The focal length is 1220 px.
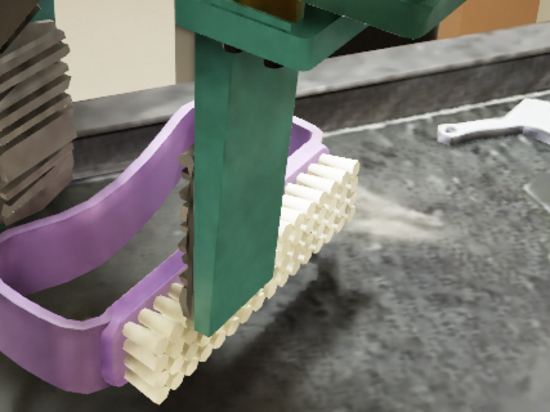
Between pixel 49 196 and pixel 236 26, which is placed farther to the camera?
pixel 49 196

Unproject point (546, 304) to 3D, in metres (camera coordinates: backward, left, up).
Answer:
(-0.330, -0.074, -0.027)

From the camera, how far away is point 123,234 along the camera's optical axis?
11.87 inches

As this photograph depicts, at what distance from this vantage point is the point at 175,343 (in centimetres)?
25.7

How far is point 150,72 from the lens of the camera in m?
2.149

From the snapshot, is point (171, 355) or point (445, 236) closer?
point (171, 355)

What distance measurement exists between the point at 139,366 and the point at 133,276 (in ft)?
0.254

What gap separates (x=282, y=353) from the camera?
0.312 meters

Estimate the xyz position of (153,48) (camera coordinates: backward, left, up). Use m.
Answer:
(-2.218, 0.220, 0.287)

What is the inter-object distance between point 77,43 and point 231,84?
2058mm

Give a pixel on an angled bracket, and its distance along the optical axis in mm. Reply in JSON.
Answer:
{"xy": [539, 115], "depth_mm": 400}

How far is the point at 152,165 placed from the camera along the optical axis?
305 mm

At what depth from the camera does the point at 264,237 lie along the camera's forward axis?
25.7 centimetres

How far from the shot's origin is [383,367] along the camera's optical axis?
0.309 meters

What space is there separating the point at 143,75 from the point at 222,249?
1.928 meters

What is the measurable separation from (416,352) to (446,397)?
17mm

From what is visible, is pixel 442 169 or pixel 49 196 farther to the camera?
pixel 442 169

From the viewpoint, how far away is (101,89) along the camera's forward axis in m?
2.099
